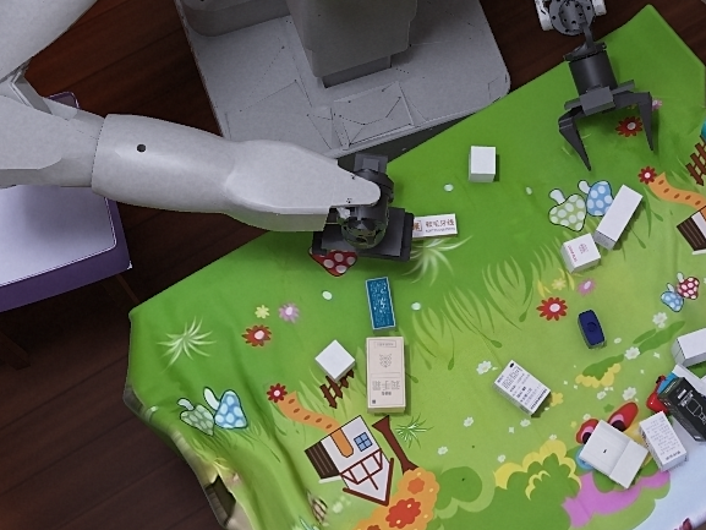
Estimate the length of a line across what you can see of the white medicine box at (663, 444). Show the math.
Real size ≈ 7.4 cm
Edge pixels: (648, 417), (675, 464)
Size in the image = √((675 - 648)² + (464 - 417)²) = 54 px
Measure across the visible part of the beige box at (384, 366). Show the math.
Real size ≈ 10.2 cm
Edge pixels: (383, 336), (386, 412)
Size in the image = √((386 - 383)² + (412 - 336)²) = 76 px
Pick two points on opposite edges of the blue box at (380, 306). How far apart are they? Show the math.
Real size ≈ 7.3 cm
Edge pixels: (376, 279), (384, 331)
Size in the image = √((384 - 376)² + (331 - 279)²) = 53 px
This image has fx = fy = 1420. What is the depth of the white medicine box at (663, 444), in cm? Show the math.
Depth = focal length · real size / size in the image = 1420 · 7.4 / 54 = 194.6 cm
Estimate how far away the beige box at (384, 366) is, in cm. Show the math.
Depth = focal length · real size / size in the image = 1420 · 10.2 / 76 = 190.6 cm
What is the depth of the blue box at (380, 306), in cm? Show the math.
Depth = focal length · real size / size in the image = 1420 · 7.3 / 53 = 195.6 cm
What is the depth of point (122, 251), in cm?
200.5
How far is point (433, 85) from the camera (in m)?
2.465
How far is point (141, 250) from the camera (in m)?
2.563
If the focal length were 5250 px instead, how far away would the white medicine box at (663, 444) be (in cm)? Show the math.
Depth = focal length · real size / size in the image = 5250 · 7.4 / 54 = 719.4 cm
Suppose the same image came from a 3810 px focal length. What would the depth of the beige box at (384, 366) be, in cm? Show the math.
Depth = focal length · real size / size in the image = 3810 · 10.2 / 76 = 511.3 cm
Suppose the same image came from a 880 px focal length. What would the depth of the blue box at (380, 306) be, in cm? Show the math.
Depth = focal length · real size / size in the image = 880 · 7.3 / 53 = 121.2 cm
